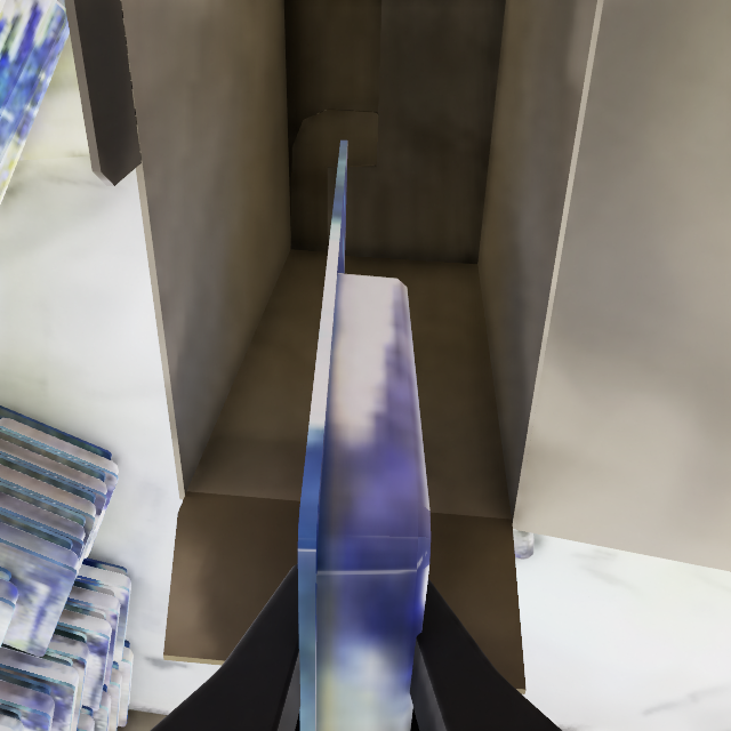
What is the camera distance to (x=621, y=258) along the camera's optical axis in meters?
0.146

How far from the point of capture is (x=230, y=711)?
69 millimetres

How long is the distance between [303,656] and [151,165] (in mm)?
106

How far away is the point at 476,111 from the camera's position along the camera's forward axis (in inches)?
11.59

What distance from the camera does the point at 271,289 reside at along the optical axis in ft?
0.955

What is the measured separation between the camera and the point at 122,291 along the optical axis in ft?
1.163

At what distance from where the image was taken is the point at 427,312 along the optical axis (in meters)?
0.284

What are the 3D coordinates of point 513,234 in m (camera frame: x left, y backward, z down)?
(-0.042, -0.216, -0.037)

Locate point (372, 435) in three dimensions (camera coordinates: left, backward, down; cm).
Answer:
(-0.1, -9.1, 0.8)

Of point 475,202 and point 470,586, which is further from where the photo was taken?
point 475,202

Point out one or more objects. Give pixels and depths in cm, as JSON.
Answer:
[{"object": "flat rectangular pack", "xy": [351, 605], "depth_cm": 8.2}]

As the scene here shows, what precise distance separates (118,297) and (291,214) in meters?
0.097

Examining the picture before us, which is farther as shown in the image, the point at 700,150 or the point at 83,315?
the point at 83,315

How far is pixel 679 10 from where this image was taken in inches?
4.88

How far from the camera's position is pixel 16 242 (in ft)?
1.138

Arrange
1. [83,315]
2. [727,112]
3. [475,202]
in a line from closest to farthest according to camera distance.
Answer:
[727,112], [475,202], [83,315]

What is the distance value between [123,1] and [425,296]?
0.180 metres

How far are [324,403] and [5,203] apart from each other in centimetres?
30.2
